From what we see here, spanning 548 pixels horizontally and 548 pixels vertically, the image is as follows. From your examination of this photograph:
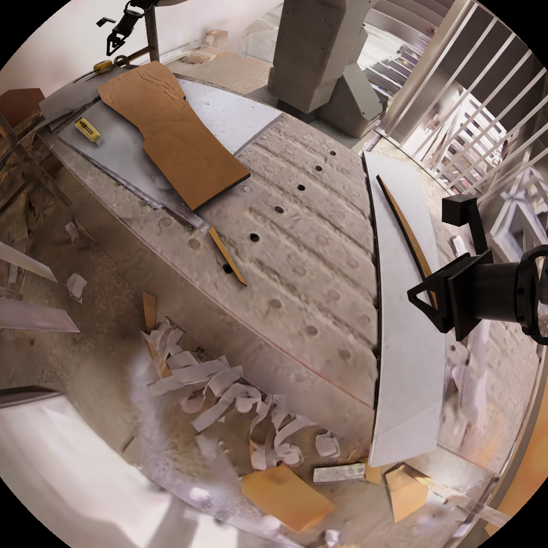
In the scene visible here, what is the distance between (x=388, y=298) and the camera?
1.072ft

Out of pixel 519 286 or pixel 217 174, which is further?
pixel 217 174

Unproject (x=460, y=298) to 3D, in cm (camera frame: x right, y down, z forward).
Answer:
(17.5, 2.3, 17.1)

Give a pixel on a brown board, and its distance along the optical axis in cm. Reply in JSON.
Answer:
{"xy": [202, 169], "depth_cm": 32.3}

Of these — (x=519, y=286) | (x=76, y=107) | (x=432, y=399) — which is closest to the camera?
(x=519, y=286)

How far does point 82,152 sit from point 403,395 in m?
0.755

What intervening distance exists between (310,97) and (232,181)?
522 mm

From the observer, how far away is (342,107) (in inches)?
27.26

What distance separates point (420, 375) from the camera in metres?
0.301

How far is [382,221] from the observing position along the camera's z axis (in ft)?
1.205

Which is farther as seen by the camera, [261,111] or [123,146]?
[261,111]

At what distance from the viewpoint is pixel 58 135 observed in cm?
34.2

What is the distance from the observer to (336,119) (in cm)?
75.5

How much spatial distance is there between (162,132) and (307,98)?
0.495 meters

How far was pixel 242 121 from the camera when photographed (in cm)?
38.4

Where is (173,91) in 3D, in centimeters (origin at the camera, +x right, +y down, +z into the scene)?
(-23.0, -41.8, 39.0)

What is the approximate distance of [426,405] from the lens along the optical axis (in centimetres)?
28.9

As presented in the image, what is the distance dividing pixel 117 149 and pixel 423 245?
23.93 inches
